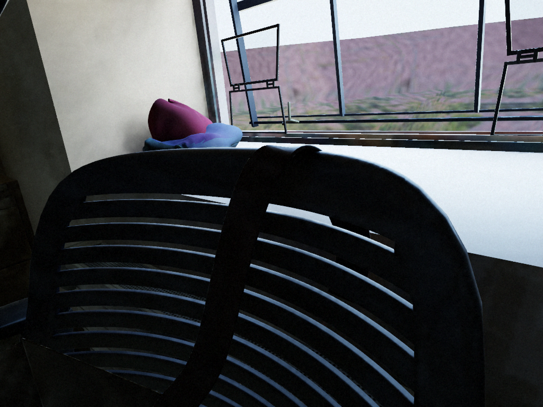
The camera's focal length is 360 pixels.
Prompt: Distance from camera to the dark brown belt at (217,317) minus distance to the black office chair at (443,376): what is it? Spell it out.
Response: One hundred eighteen millimetres

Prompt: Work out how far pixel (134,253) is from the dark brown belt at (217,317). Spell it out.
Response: One hundred forty-seven millimetres

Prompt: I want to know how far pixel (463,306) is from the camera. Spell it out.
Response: One hundred seventy-nine millimetres

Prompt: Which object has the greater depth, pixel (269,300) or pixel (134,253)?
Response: Pixel (134,253)

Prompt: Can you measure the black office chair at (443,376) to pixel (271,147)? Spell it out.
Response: One hundred ninety-five millimetres

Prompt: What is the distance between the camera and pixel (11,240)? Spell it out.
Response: One thousand twenty-seven millimetres

